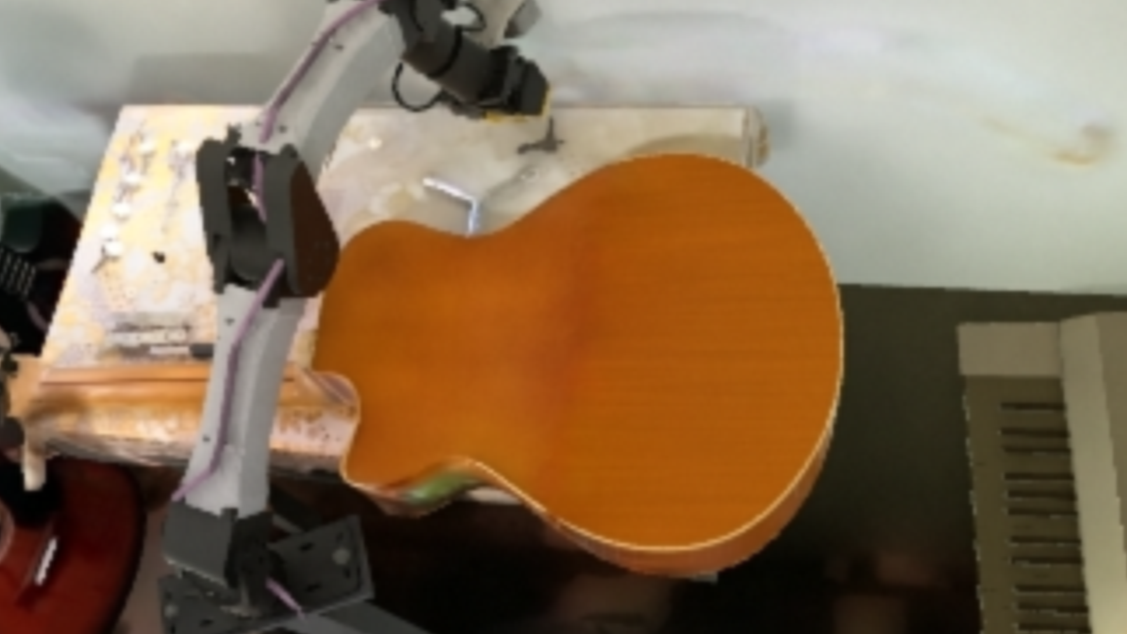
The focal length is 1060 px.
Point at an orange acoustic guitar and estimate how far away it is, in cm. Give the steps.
Position in the image: (680, 317)
Endpoints: (532, 511), (613, 161)
Size in the image = sqrt((613 - 532)**2 + (511 - 161)**2) = 359 px
Actual size ~ 33.2 cm
Depth = focal length * actual size / size in the image = 1060 * 33.2 / 359 = 98.0 cm
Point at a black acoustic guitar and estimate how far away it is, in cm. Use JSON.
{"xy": [36, 236], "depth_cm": 162.1}
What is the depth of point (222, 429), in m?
0.87
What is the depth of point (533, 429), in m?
0.90
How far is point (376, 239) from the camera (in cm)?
101.9
